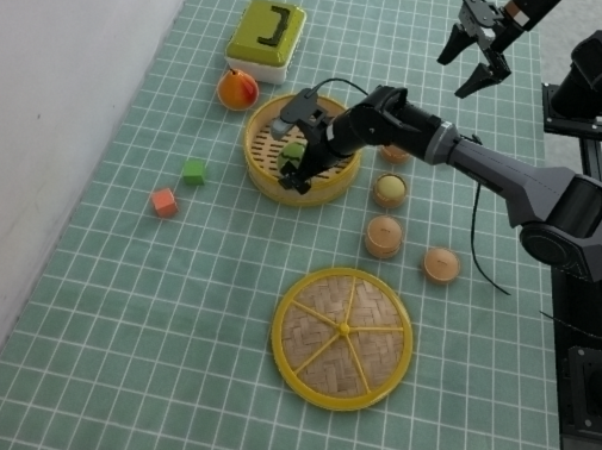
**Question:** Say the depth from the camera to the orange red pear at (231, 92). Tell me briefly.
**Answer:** Estimated at 91.2cm.

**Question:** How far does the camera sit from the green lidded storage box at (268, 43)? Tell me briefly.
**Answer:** About 94.6cm from the camera.

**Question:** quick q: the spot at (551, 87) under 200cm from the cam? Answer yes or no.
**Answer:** yes

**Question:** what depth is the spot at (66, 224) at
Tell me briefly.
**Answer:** 86.1cm, roughly.

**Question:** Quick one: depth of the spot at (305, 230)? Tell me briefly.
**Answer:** The camera is 84.2cm from the spot at (305, 230).

